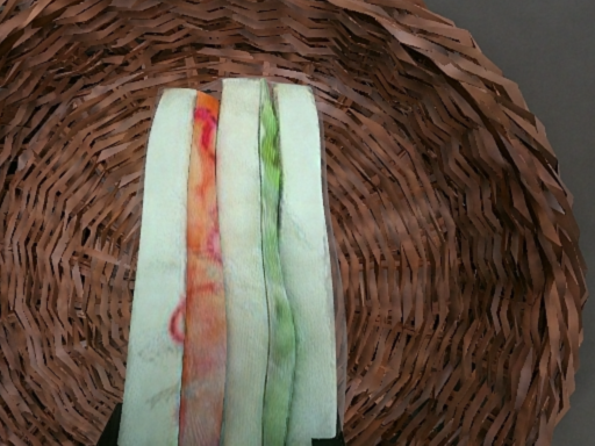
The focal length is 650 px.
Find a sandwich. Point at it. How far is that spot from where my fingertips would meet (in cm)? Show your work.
Where the fingertips would meet: at (231, 439), depth ≈ 15.8 cm
Sandwich: at (230, 324), depth ≈ 14.8 cm
Forward = object depth − fingertip depth = 14.8 − 15.8 = -1.0 cm
Right of the fingertips ≈ 0.0 cm
Down from the fingertips ≈ -3.0 cm
Total distance = √(forward² + right² + down²) = √((-1.0)² + 0.0² + (-3.0)²) = 3.2 cm
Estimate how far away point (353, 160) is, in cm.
28.4
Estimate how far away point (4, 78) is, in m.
0.266
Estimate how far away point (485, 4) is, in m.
0.279
